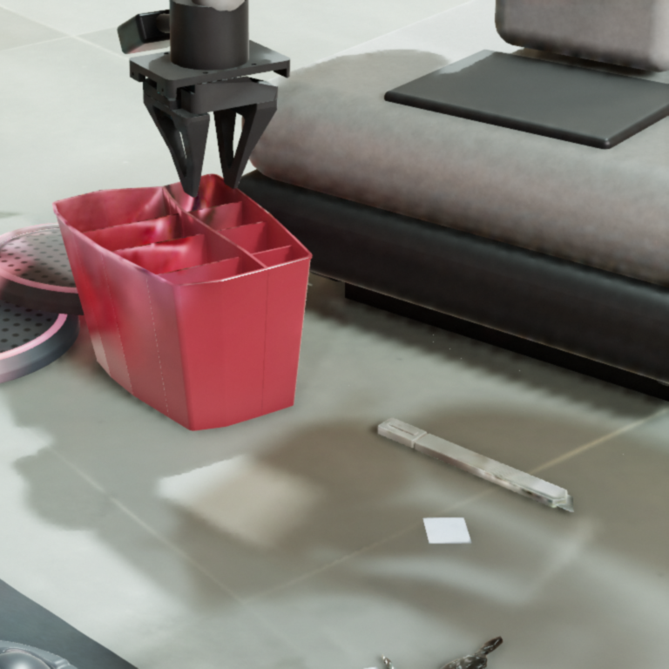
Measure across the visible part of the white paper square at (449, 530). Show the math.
True size ≈ 2.8 cm
Opposite edges: (426, 530), (467, 530)
Apparent size = 467 − 426 = 41 px
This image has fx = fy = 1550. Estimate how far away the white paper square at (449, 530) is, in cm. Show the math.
Depth = focal length × true size / apparent size = 1550 × 2.8 / 41 = 105.9 cm
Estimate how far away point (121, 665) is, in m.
0.910
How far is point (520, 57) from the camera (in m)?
1.301
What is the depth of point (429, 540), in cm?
103.3
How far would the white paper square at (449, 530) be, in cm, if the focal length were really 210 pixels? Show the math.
Depth = focal length × true size / apparent size = 210 × 2.8 / 41 = 14.3 cm
